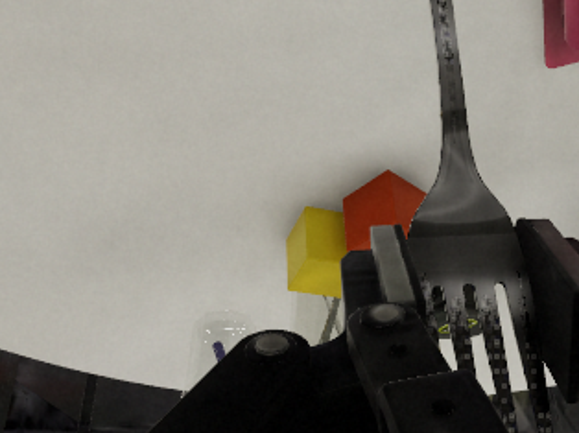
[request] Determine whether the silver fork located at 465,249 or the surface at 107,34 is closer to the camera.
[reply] The silver fork located at 465,249.
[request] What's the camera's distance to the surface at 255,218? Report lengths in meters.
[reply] 0.604 m.
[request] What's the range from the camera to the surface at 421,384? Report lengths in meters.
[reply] 0.094 m.
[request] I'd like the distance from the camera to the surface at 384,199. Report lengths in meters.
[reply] 0.544 m.
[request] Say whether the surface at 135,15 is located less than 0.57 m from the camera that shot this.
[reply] Yes.
